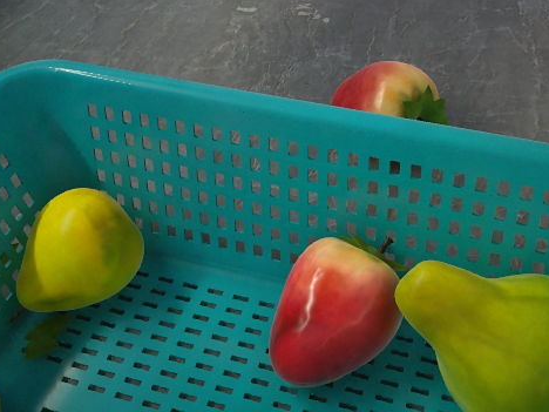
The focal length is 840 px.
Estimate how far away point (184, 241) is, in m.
0.473
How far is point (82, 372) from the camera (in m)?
0.426
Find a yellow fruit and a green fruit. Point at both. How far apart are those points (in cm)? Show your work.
Yellow fruit: pixel (88, 259), depth: about 42.6 cm
Green fruit: pixel (455, 308), depth: about 36.1 cm
Difference in the image plane: about 17.8 cm
Depth difference = 42.6 - 36.1 = 6.5 cm
Straight-line distance = sqrt(difference in the image plane^2 + depth difference^2) = sqrt(17.8^2 + 6.5^2) = 18.9 cm
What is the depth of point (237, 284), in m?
0.465
